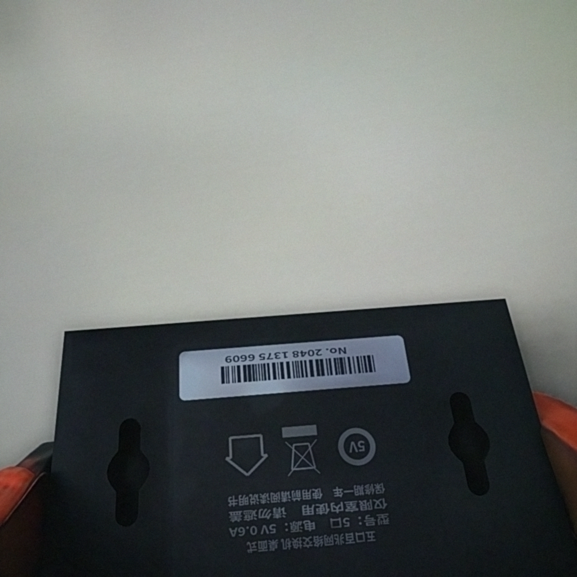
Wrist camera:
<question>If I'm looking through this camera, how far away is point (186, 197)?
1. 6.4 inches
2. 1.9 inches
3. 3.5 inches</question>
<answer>1</answer>
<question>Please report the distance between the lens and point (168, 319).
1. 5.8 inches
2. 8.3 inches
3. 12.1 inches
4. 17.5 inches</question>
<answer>1</answer>
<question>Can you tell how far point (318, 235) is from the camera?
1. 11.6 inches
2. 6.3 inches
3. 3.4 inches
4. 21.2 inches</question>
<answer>2</answer>
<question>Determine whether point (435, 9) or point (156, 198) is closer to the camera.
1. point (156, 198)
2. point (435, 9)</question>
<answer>1</answer>
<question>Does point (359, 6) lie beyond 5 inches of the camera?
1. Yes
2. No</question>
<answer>1</answer>
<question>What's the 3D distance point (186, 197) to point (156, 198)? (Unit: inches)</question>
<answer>0.3 inches.</answer>
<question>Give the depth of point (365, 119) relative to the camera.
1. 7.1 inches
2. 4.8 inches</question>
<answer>1</answer>
